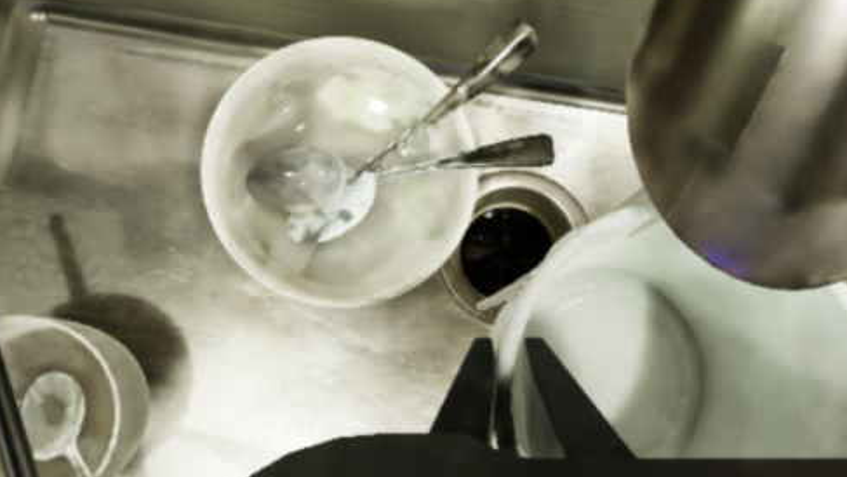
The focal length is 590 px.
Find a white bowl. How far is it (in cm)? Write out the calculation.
Pixel: (380, 221)
Opposite edges: (202, 172), (477, 172)
Apparent size = 477 - 202 = 275 px
True size ≈ 16.7 cm
Depth = focal length × true size / apparent size = 590 × 16.7 / 275 = 35.8 cm
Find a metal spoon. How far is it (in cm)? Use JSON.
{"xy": [513, 53], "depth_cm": 34.6}
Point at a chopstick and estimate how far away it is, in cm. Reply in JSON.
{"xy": [18, 436], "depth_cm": 29.6}
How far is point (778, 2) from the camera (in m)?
0.069
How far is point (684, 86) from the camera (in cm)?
7.9
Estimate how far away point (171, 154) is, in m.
0.411
